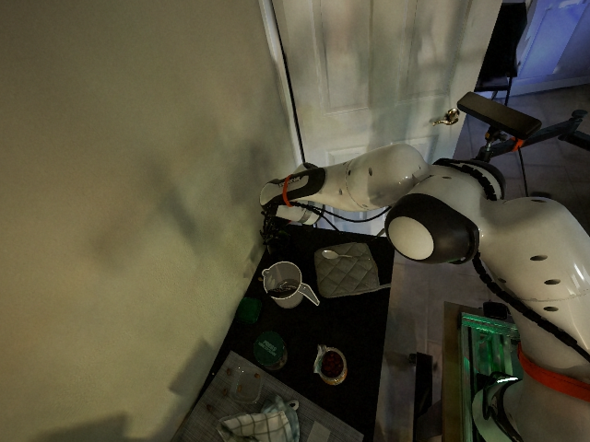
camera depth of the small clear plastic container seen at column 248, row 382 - 0.791 m
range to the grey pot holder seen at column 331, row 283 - 0.932 m
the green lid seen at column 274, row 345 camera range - 0.739 m
